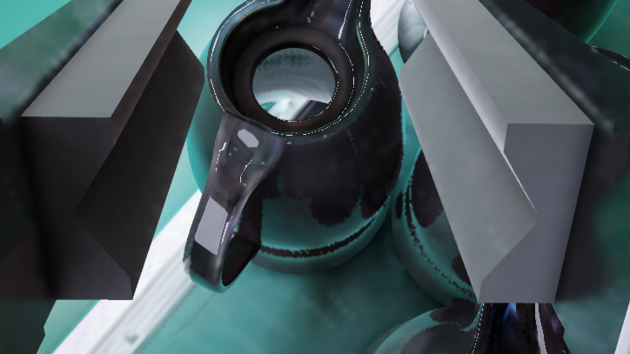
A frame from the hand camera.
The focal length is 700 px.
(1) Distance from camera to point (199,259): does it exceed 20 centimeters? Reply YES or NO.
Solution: YES
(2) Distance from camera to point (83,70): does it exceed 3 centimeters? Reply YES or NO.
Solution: YES
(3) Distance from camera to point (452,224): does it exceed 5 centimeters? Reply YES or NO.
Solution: YES
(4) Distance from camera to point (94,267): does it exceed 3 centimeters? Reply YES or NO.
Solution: YES
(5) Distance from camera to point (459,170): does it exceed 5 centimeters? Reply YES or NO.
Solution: YES
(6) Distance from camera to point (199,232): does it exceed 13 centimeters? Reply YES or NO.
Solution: YES
